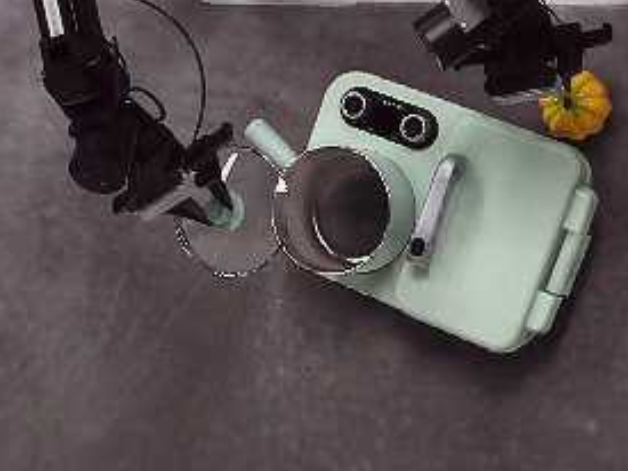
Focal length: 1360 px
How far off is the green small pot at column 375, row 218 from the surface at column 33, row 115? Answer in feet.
~1.9 ft.
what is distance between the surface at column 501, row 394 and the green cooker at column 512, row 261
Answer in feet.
~0.6 ft.
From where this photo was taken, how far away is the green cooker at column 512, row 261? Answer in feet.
~5.3 ft.
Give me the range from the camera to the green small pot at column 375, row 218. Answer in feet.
~5.6 ft.
